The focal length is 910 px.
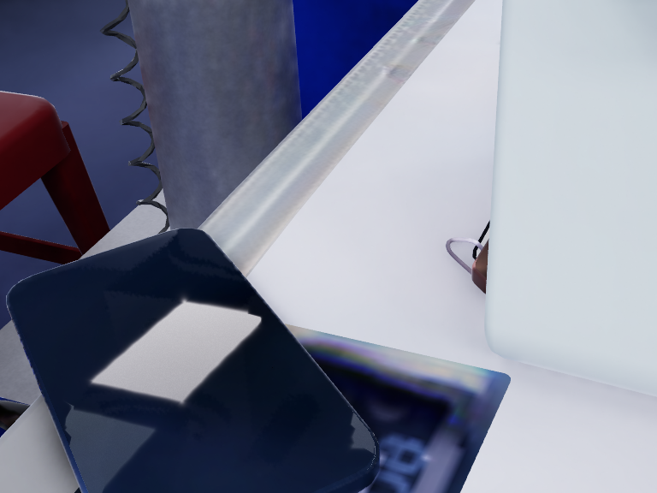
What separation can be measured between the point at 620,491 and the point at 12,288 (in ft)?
0.743

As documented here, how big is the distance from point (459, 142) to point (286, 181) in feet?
0.279

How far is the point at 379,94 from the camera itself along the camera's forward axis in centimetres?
47.5

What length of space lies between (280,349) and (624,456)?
0.111 m

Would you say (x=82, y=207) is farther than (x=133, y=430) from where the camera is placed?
Yes

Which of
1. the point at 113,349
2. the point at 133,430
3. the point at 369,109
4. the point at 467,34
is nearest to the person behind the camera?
the point at 133,430

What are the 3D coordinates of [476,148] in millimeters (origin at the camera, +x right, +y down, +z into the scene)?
(68, -45, 423)

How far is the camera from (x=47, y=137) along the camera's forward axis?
1.216m

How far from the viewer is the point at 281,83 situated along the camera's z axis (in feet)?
2.867

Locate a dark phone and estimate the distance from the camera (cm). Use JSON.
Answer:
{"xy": [154, 326], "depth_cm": 31.8}

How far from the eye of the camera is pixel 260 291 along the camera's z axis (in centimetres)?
34.4

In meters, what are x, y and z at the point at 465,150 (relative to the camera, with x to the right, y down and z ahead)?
(0.063, -0.044, 0.423)

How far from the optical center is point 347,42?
1.490m

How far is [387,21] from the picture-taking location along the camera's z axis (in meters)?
1.440

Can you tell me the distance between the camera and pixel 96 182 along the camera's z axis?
76.69 inches

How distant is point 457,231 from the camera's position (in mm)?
369

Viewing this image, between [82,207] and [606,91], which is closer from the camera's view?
[606,91]

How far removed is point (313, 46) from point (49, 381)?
1283 mm
